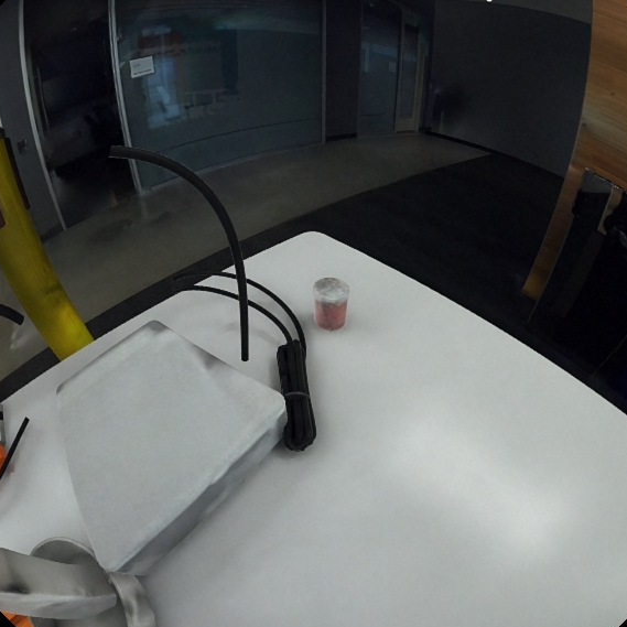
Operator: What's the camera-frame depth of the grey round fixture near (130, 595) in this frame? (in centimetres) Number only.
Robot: 9.6
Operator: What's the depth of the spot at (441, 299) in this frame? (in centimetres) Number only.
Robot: 32.5
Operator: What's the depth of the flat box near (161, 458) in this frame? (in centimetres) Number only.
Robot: 15.0
